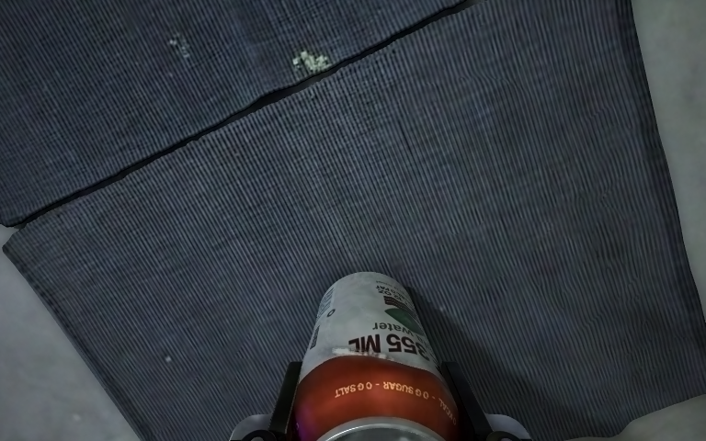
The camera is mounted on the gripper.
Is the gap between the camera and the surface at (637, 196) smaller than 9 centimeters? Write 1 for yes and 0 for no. 0
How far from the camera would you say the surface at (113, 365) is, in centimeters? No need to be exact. 23 centimeters.
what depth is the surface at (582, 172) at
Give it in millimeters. 203 millimeters.
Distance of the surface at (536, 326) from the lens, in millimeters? 224 millimeters.
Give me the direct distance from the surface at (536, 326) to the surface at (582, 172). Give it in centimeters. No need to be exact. 12 centimeters.
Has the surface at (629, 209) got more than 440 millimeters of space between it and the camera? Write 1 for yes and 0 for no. 0
